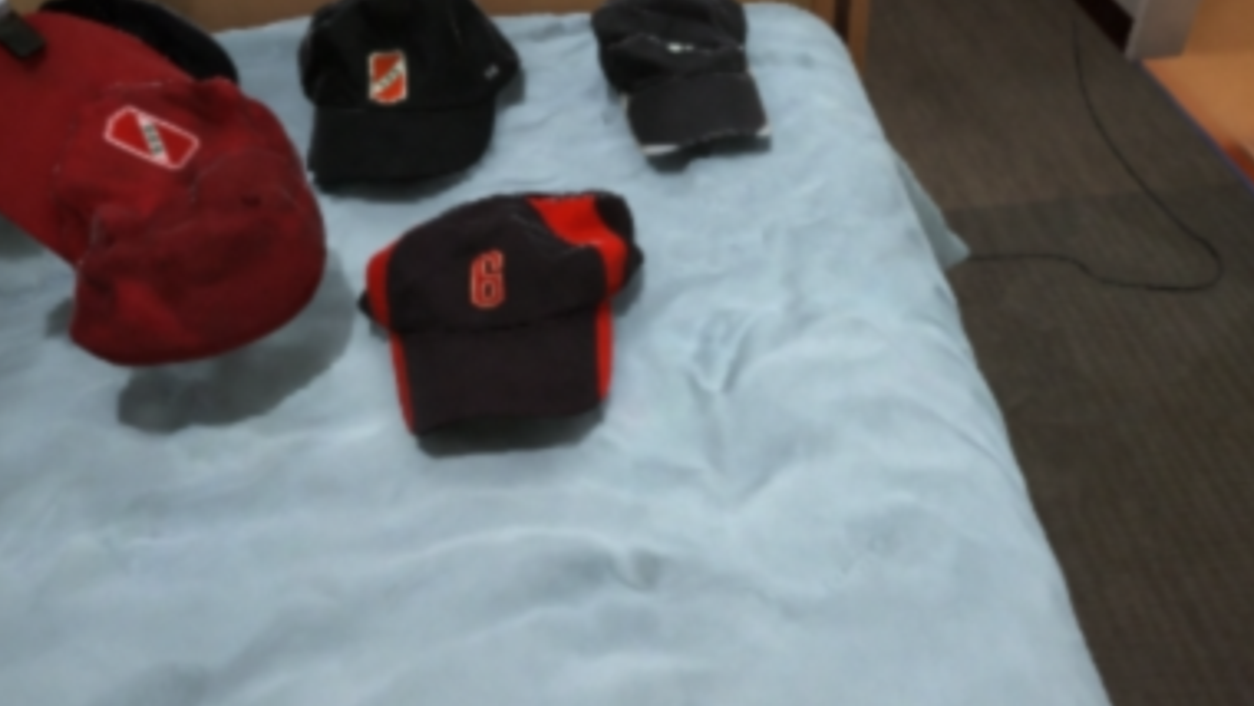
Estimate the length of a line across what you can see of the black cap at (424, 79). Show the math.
True span ≈ 19.9 cm
Edges: (303, 88), (514, 74)
Apparent span = √((514 − 303)² + (88 − 74)²) = 211 px
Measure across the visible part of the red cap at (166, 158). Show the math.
True span ≈ 16.1 cm
Edges: (44, 247), (250, 99)
Apparent span = √((250 − 44)² + (247 − 99)²) = 254 px
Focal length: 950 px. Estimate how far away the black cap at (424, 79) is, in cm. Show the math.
Depth = focal length × true span ÷ apparent span = 950 × 19.9 ÷ 211 = 89.6 cm
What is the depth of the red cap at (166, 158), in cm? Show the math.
Depth = focal length × true span ÷ apparent span = 950 × 16.1 ÷ 254 = 60.2 cm
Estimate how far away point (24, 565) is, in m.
0.581
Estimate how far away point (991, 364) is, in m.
1.743
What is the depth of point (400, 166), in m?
0.827
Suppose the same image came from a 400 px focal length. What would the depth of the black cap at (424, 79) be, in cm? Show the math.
Depth = focal length × true span ÷ apparent span = 400 × 19.9 ÷ 211 = 37.7 cm
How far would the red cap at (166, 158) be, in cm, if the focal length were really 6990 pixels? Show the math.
Depth = focal length × true span ÷ apparent span = 6990 × 16.1 ÷ 254 = 443.1 cm
